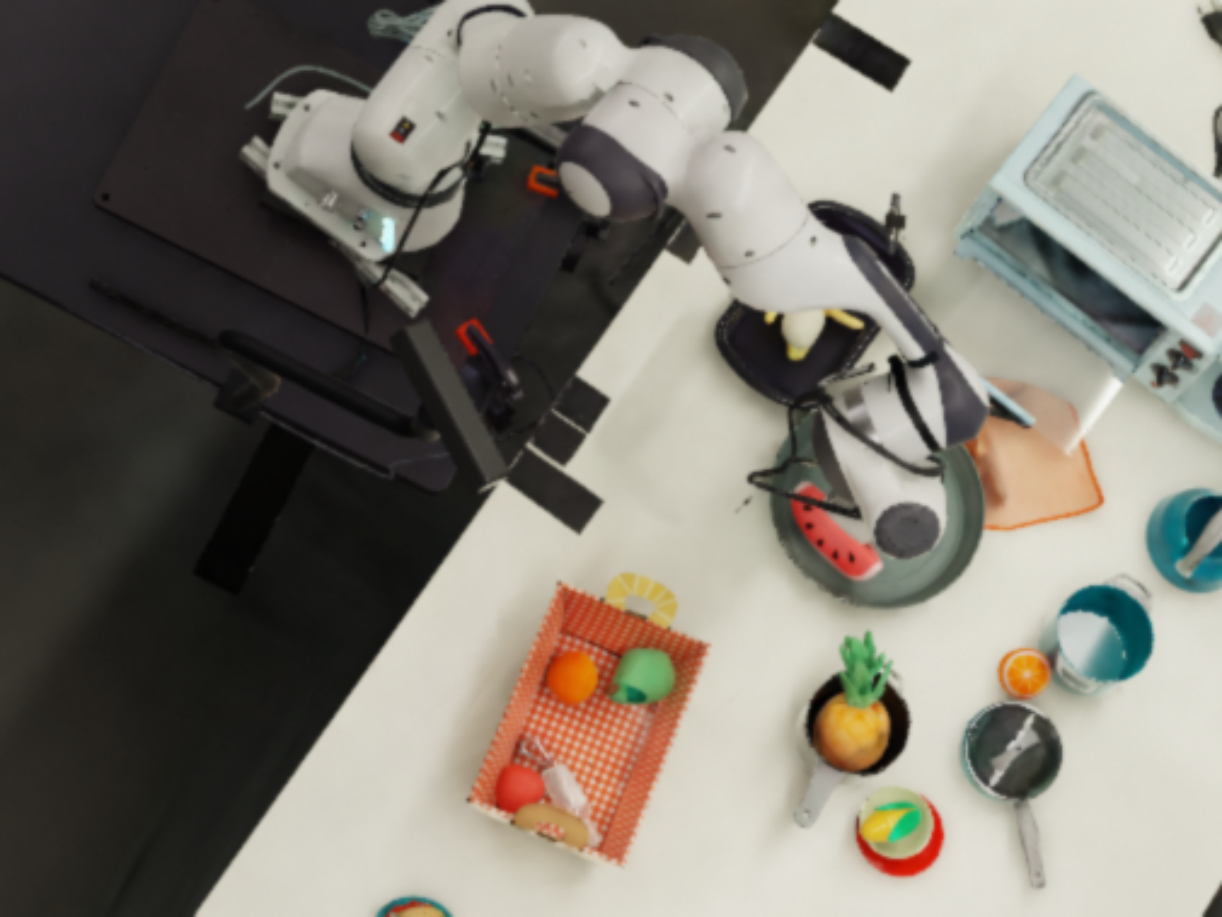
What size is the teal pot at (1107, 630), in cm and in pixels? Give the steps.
Real span ≈ 12.4 cm
Opposite edges: (1050, 662), (1149, 613)
Span in pixels = √((1149 − 1050)² + (662 − 613)²) = 110 px
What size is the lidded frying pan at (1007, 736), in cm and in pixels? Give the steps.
Real span ≈ 11.3 cm
Opposite edges: (963, 751), (1062, 751)
Span in pixels = 1062 − 963 = 99 px
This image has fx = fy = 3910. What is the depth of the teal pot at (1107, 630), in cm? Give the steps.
Distance = focal length × real span / span in pixels = 3910 × 12.4 / 110 = 440.8 cm
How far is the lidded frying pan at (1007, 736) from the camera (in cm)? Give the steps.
Distance = focal length × real span / span in pixels = 3910 × 11.3 / 99 = 446.3 cm
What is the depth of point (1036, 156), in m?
4.387
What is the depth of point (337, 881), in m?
4.179
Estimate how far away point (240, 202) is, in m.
4.433
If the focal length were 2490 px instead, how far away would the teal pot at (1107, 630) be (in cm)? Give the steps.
Distance = focal length × real span / span in pixels = 2490 × 12.4 / 110 = 280.7 cm
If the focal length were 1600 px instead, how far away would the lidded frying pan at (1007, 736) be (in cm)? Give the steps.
Distance = focal length × real span / span in pixels = 1600 × 11.3 / 99 = 182.6 cm
